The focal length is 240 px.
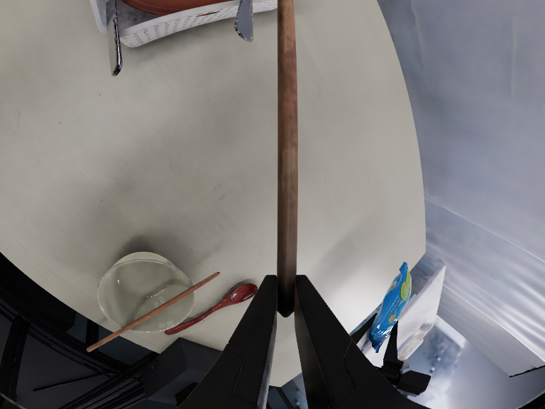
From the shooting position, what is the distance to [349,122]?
35.9 centimetres

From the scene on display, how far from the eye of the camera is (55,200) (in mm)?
206

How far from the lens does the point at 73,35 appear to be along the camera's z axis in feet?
0.49

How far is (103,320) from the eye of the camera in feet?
0.95

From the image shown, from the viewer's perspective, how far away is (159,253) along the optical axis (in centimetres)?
29.8

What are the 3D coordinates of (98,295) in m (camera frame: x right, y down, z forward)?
(-0.201, 0.105, 0.218)

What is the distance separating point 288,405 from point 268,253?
1.53 meters

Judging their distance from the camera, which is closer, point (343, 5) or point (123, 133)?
point (123, 133)

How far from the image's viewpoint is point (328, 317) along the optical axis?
64mm

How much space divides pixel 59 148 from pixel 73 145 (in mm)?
19

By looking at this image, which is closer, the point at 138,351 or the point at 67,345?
the point at 67,345

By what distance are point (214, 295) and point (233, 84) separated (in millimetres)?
314

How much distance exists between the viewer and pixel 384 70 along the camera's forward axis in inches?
13.83

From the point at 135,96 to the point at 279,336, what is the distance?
1.773 feet

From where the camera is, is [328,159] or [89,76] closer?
[89,76]

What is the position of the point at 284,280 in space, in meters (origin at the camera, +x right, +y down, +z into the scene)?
(0.004, 0.027, 0.082)

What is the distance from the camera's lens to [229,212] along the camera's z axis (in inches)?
12.80
